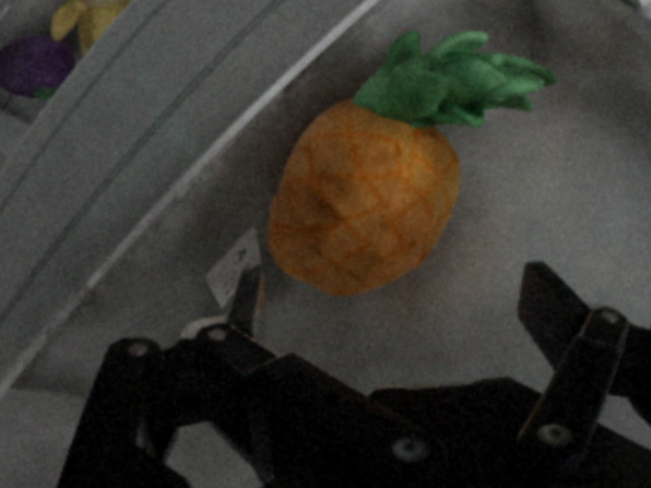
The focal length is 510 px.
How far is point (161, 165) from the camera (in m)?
0.122
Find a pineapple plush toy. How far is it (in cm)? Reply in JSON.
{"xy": [370, 172], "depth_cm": 18.9}
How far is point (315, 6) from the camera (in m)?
0.109
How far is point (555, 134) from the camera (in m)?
0.239
